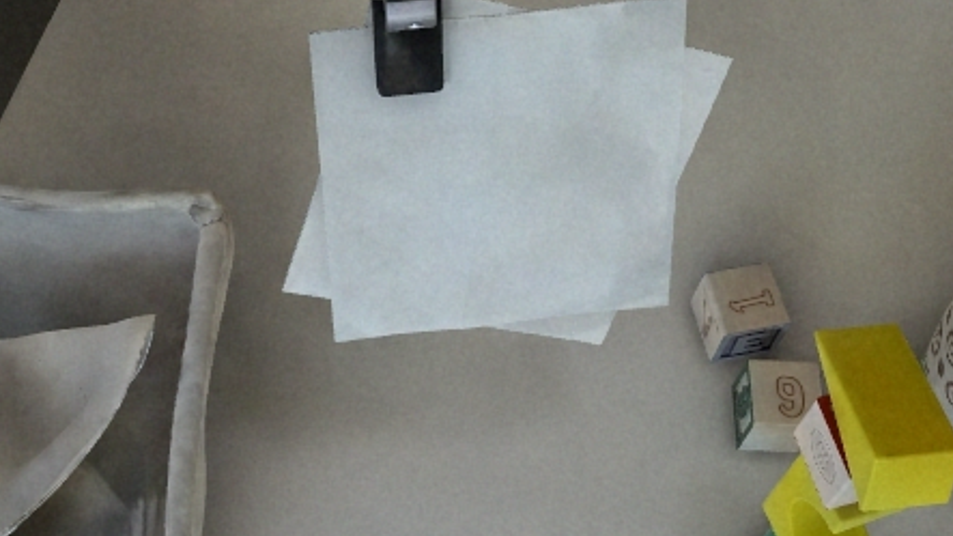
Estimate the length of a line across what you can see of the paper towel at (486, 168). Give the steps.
Actual size ≈ 12.4 cm
Endpoints: (320, 165), (681, 172)
Apparent size = √((681 − 320)² + (172 − 165)²) = 361 px
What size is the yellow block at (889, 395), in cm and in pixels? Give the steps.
Actual size ≈ 6.3 cm
Endpoints: (871, 325), (919, 505)
Apparent size = √((919 − 871)² + (505 − 325)²) = 186 px
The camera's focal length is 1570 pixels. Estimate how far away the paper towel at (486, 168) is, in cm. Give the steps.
Distance = focal length × actual size ÷ apparent size = 1570 × 12.4 ÷ 361 = 53.9 cm
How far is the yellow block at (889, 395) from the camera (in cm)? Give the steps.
Distance = focal length × actual size ÷ apparent size = 1570 × 6.3 ÷ 186 = 53.2 cm
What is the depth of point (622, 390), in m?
0.69
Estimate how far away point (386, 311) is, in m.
0.56
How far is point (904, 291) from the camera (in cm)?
71.0
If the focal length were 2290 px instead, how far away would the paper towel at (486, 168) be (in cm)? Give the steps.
Distance = focal length × actual size ÷ apparent size = 2290 × 12.4 ÷ 361 = 78.7 cm
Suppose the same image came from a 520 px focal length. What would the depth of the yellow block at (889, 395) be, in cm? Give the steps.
Distance = focal length × actual size ÷ apparent size = 520 × 6.3 ÷ 186 = 17.6 cm
